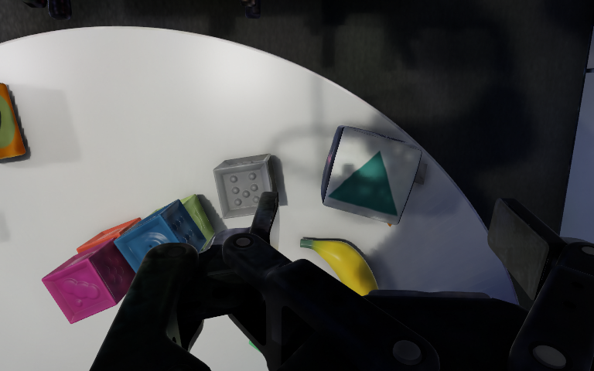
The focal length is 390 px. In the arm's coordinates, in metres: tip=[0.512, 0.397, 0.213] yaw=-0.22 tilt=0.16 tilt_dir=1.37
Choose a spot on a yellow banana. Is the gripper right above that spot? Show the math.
Yellow banana: pixel (344, 260)
Where the gripper would land: (342, 143)
Offset right in the picture ~ 0.013 m
Offset up in the picture ~ -0.137 m
Picture right, in the arm's axes = (cos(yaw), sin(yaw)) = (cos(-0.22), sin(-0.22)) = (0.976, -0.218)
Picture up, in the arm's axes = (-sin(yaw), cos(yaw)) = (0.218, 0.976)
Move = offset right * picture right + offset up * picture up = 0.013 * (0.976, -0.218) + (-0.137) * (0.218, 0.976) = (-0.017, -0.137) m
Target = tip + move = (0.512, 0.397) + (-0.017, -0.137) = (0.495, 0.260) m
Length of the move = sqrt((-0.017)**2 + (-0.137)**2) = 0.138 m
Lined up (within 0.02 m)? 0.138 >= 0.02, so no
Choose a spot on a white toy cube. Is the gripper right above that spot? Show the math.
White toy cube: pixel (352, 187)
Where the gripper would land: (342, 143)
Offset right in the picture ~ 0.011 m
Offset up in the picture ~ -0.042 m
Picture right, in the arm's axes = (cos(yaw), sin(yaw)) = (cos(-0.22), sin(-0.22)) = (0.976, -0.218)
Picture up, in the arm's axes = (-sin(yaw), cos(yaw)) = (0.218, 0.976)
Move = offset right * picture right + offset up * picture up = 0.011 * (0.976, -0.218) + (-0.042) * (0.218, 0.976) = (0.002, -0.043) m
Target = tip + move = (0.512, 0.397) + (0.002, -0.043) = (0.514, 0.354) m
Length of the move = sqrt(0.002**2 + (-0.043)**2) = 0.043 m
Lined up (within 0.02 m)? 0.043 >= 0.02, so no
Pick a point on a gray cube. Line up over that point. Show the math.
Gray cube: pixel (233, 199)
Where the gripper would land: (342, 143)
Offset right in the picture ~ -0.106 m
Offset up in the picture ~ -0.065 m
Picture right, in the arm's axes = (cos(yaw), sin(yaw)) = (cos(-0.22), sin(-0.22)) = (0.976, -0.218)
Picture up, in the arm's axes = (-sin(yaw), cos(yaw)) = (0.218, 0.976)
Move = offset right * picture right + offset up * picture up = -0.106 * (0.976, -0.218) + (-0.065) * (0.218, 0.976) = (-0.118, -0.040) m
Target = tip + move = (0.512, 0.397) + (-0.118, -0.040) = (0.394, 0.357) m
Length of the move = sqrt((-0.118)**2 + (-0.040)**2) = 0.125 m
Lined up before the move (within 0.02 m)? 0.125 >= 0.02, so no
